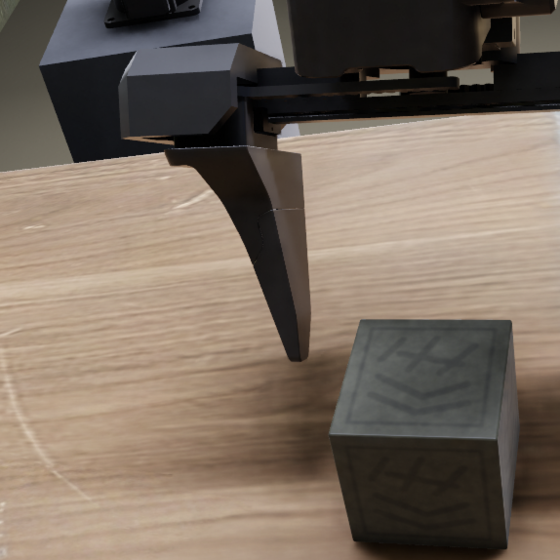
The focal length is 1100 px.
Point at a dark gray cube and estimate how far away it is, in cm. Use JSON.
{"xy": [447, 394], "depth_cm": 34.3}
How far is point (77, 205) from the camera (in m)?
0.57
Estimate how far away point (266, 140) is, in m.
0.36
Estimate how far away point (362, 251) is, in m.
0.50
